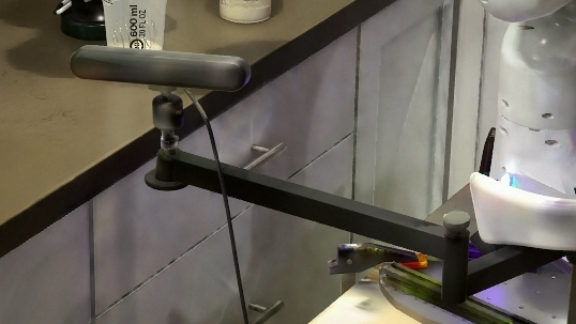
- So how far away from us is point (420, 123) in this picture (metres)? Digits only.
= 3.37
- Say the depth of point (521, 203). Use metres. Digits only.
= 2.17
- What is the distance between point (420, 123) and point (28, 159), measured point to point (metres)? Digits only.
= 0.90
